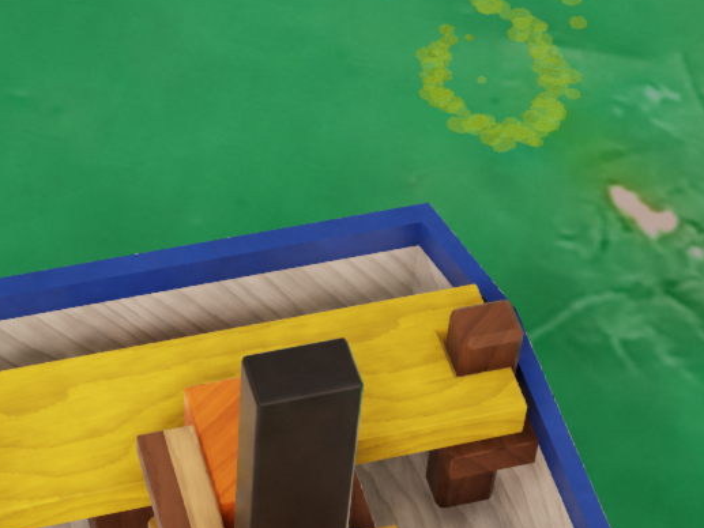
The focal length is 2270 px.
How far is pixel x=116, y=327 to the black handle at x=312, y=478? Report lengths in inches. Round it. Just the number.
5

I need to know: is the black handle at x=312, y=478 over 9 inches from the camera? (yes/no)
yes

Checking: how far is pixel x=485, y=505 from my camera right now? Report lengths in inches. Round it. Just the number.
18

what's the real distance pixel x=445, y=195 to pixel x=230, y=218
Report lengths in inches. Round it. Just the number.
2

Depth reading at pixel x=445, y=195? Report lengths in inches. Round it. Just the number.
24

